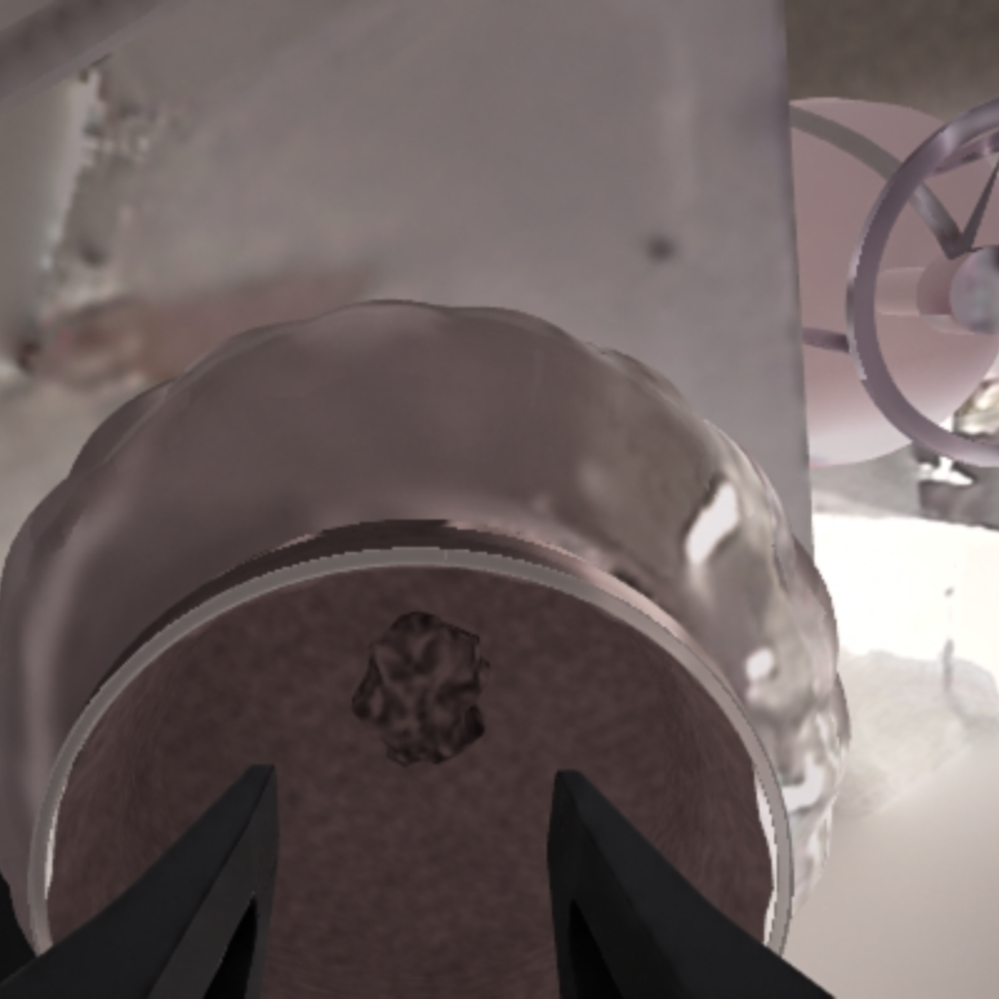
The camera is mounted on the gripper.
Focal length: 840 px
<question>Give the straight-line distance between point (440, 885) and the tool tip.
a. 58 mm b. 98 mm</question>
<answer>a</answer>
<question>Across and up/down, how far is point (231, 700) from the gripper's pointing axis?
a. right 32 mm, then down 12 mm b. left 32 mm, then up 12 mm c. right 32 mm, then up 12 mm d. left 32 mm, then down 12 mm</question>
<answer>d</answer>
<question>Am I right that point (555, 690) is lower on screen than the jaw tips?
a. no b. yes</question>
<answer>a</answer>
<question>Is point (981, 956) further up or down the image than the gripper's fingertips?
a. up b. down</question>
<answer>b</answer>
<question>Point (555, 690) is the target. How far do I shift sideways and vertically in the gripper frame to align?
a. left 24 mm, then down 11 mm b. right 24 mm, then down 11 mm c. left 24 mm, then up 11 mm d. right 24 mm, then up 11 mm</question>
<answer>b</answer>
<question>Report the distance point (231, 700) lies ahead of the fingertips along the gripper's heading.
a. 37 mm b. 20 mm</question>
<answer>a</answer>
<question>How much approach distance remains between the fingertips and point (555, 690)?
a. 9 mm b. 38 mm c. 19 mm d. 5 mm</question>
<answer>b</answer>
